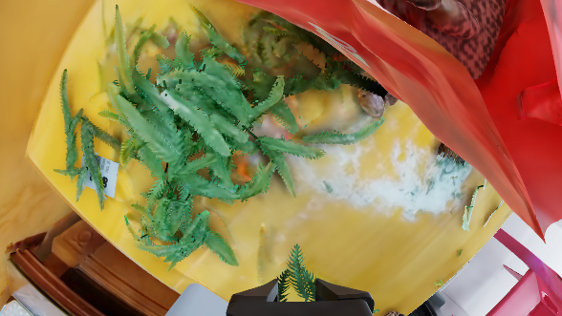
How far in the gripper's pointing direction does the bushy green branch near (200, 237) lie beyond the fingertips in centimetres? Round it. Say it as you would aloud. Seven centimetres
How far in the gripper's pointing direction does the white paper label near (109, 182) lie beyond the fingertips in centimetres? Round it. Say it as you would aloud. Seven centimetres
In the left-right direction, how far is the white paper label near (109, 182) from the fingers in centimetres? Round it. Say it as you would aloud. Twenty-two centimetres to the left
